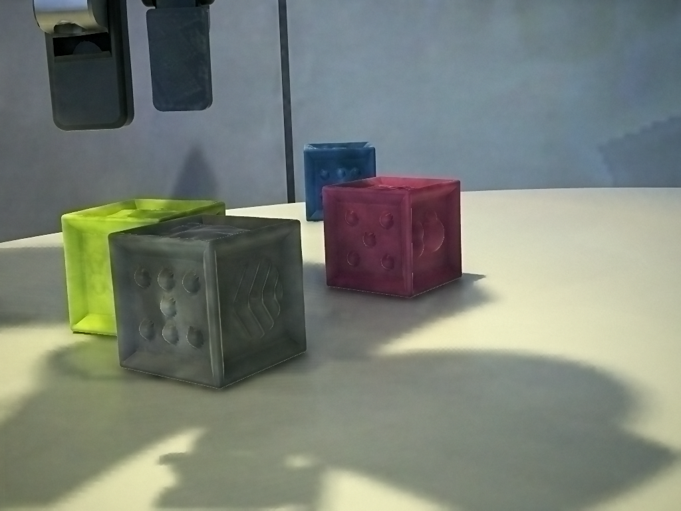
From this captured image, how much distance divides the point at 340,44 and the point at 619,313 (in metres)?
0.999

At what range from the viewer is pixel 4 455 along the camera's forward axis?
0.954 ft

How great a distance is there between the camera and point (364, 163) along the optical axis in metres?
0.707

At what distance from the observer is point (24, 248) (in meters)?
0.643

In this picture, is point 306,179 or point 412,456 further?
point 306,179

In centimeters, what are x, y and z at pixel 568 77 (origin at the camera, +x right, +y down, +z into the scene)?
(31.5, -24.5, 129.7)

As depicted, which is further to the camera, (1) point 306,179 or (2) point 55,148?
(2) point 55,148

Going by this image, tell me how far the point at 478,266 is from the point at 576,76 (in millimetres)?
837

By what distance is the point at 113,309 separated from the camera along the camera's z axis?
41.9 centimetres

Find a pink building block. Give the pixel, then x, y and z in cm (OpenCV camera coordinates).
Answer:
[381,255], at (2.1, 0.0, 47.7)

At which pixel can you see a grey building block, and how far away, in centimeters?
(233,310), 34.9 centimeters

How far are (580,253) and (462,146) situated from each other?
805 millimetres

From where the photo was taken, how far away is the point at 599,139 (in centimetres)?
130.4

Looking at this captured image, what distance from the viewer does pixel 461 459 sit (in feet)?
0.905

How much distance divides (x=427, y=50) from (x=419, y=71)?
32mm

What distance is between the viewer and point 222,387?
0.343m

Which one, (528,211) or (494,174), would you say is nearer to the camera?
(528,211)

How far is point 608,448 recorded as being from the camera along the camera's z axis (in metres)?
0.280

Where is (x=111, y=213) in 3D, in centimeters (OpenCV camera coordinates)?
(-10.7, -1.9, 43.7)
